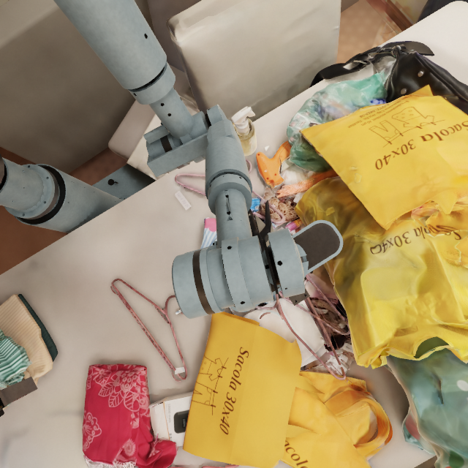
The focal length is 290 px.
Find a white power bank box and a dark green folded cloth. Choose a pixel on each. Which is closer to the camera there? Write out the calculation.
White power bank box: at (176, 417), depth ≈ 69.3 cm
Dark green folded cloth: at (46, 336), depth ≈ 77.2 cm
Compare the depths: 69.3 < 77.2
Answer: white power bank box
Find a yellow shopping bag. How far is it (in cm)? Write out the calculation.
Position in the image: (221, 421)
Edges: (242, 465), (274, 332)
Size in pixels = √((274 − 242)² + (465 − 332)²) = 137 px
Physical size ≈ 29.2 cm
Distance = focal length × physical size / size in pixels = 290 × 29.2 / 137 = 61.8 cm
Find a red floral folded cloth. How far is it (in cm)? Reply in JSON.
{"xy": [115, 434], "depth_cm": 64.9}
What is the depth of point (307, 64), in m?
0.866
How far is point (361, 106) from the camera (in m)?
0.713
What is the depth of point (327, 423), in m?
0.672
